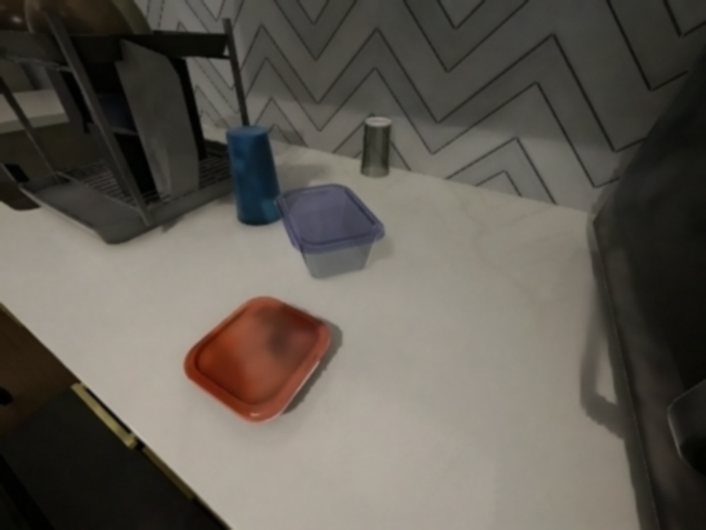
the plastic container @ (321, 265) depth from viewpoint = 35 cm
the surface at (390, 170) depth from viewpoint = 68 cm
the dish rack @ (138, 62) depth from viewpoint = 34 cm
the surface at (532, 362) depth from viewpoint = 29 cm
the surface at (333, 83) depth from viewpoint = 66 cm
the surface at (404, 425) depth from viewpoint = 24 cm
